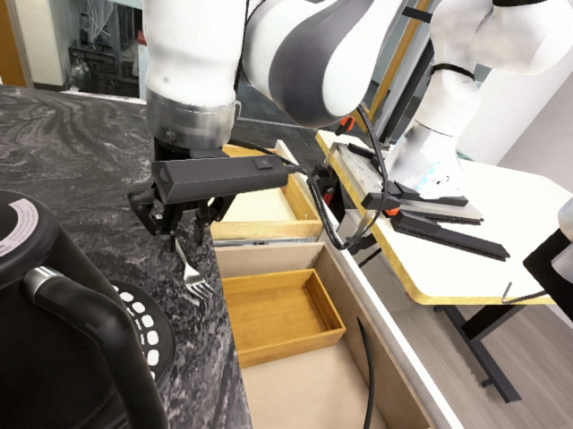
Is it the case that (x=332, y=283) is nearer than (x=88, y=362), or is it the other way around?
(x=88, y=362)

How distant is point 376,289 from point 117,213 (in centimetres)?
164.4

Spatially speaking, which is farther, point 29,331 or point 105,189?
point 105,189

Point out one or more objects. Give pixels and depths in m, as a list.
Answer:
- silver fork (197, 278): 0.406 m
- power cord (365, 341): 0.527 m

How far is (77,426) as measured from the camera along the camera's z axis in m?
0.225

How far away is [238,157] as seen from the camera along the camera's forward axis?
0.292 metres

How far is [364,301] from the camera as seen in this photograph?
558 millimetres

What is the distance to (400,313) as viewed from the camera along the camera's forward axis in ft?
5.563

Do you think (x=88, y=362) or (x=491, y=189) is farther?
(x=491, y=189)

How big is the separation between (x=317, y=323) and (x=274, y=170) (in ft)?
1.389

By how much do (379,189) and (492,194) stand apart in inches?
22.21

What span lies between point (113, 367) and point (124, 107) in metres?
0.778

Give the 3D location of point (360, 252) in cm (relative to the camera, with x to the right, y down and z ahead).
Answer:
(52.6, 27.1, 203.8)

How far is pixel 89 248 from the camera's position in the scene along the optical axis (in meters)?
0.398

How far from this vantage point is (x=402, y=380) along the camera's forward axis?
0.463 m

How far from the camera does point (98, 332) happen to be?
151mm

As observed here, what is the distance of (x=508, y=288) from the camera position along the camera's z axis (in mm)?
523

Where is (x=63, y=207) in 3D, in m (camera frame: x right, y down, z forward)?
(-0.344, -0.010, 0.441)
